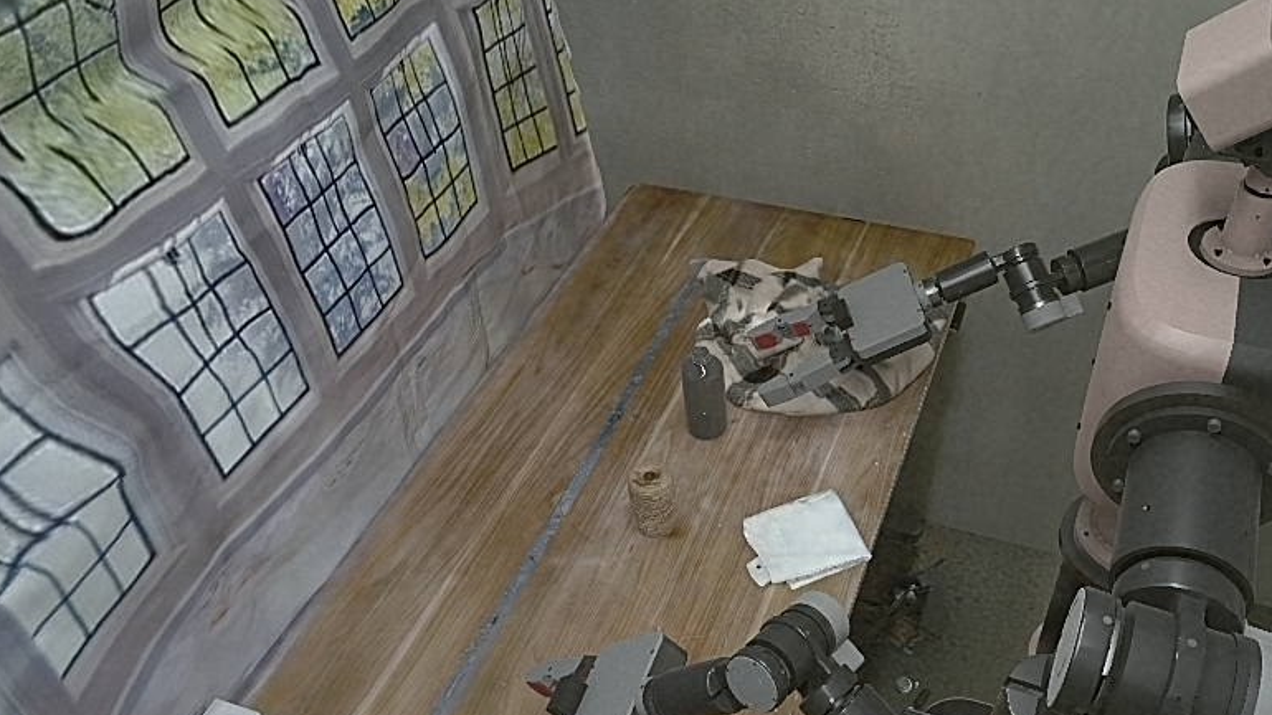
(1) Would you mind estimating how wide the white folded cloth is (m)? Just the number.
Solution: 0.16
